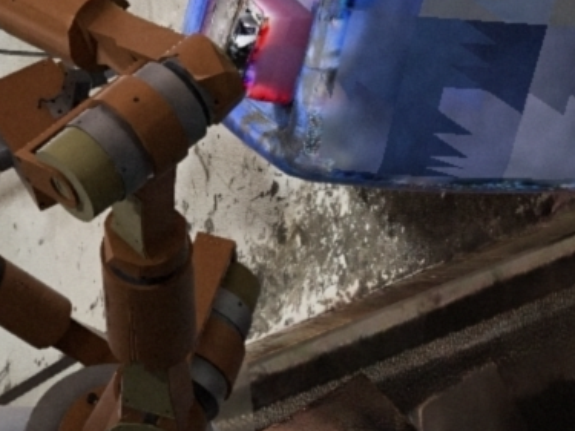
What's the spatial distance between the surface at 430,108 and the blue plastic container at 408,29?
It's about 0.08 metres.
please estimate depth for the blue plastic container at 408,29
3.19 metres.
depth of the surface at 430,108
It's 3.24 metres away.
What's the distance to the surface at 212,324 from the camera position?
2.86 metres, roughly.
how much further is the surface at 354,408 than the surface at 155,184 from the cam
By about 1.94 metres.
